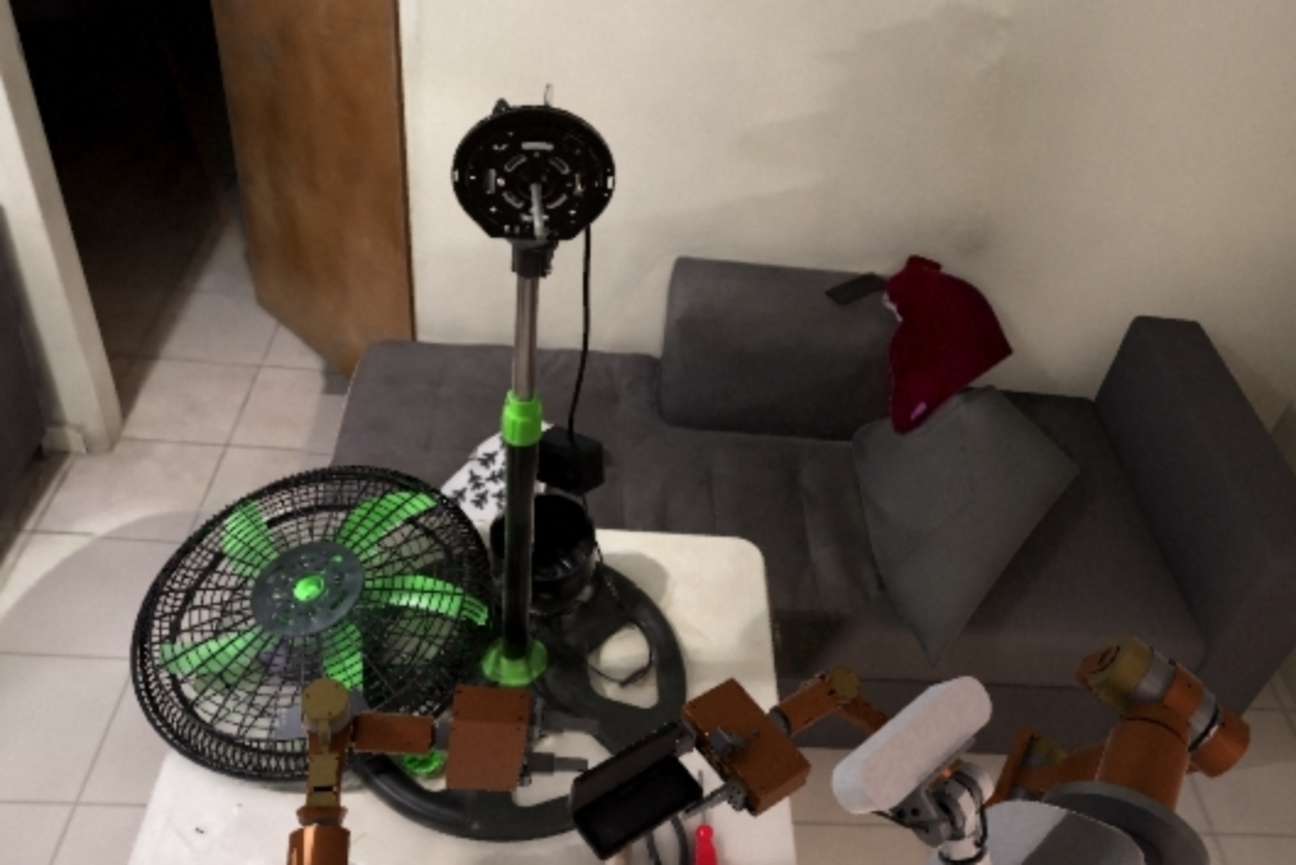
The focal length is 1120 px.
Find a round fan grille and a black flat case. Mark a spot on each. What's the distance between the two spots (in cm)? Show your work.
Round fan grille: pixel (322, 611), depth ≈ 153.3 cm
Black flat case: pixel (652, 804), depth ≈ 130.7 cm
Offset across the image ≈ 50.7 cm
Depth offset = 153.3 - 130.7 = 22.6 cm
Distance = √(offset across the image² + depth offset²) = √(50.7² + 22.6²) = 55.5 cm
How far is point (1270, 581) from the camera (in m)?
2.202
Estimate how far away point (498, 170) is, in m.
1.026
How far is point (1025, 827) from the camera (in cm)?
101.5
